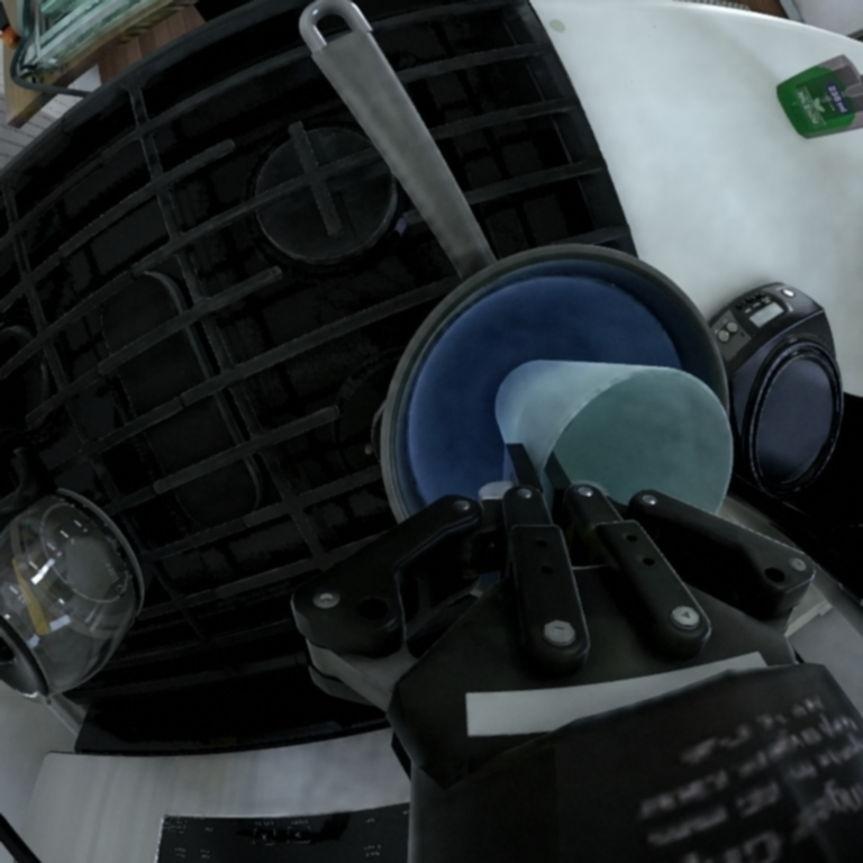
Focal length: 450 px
Prompt: Is the stove grate seen at <74, 116> on the left or right of the gripper as seen in the photo?
a) left
b) right
Response: a

Prompt: fingertips to the stove grate seen at <74, 116>, forward component along the tool axis only?
a) 0.190 metres
b) 0.126 metres
Response: b

Prompt: Up-down offset from the TCP line to the stove grate seen at <74, 116>, per the wrist camera?
a) 0.231 metres up
b) 0.231 metres down
Response: a

